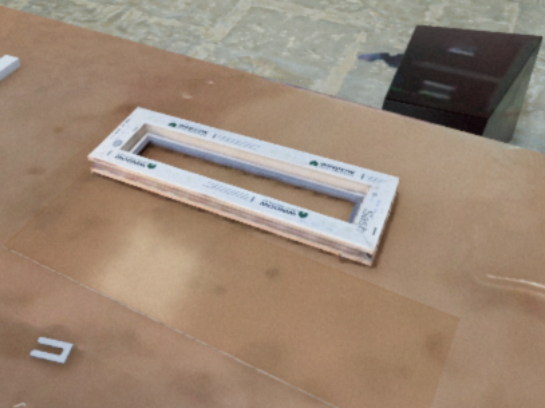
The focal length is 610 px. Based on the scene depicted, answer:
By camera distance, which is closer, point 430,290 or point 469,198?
point 430,290

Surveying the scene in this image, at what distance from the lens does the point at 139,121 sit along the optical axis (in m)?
1.123

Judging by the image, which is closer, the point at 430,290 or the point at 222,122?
the point at 430,290

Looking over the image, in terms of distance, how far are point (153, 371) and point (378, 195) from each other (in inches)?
17.75

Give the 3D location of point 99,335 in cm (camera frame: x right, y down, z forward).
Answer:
(-23.8, 18.0, 83.0)

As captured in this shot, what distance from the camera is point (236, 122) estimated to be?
1.198 metres

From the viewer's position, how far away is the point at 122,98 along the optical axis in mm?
1244

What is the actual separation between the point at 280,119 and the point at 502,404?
0.648 meters

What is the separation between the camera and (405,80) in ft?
6.434

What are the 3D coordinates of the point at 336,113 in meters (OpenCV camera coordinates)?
(0.127, -0.182, 1.234)

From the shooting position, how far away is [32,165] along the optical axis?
3.543ft

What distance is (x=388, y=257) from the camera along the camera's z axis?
37.81 inches

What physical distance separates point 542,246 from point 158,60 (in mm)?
860

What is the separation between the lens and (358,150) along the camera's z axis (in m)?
1.149

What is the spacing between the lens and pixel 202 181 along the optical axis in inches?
39.63

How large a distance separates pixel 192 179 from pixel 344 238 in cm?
26.9

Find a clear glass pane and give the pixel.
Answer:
[376, 361]

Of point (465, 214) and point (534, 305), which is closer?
point (534, 305)
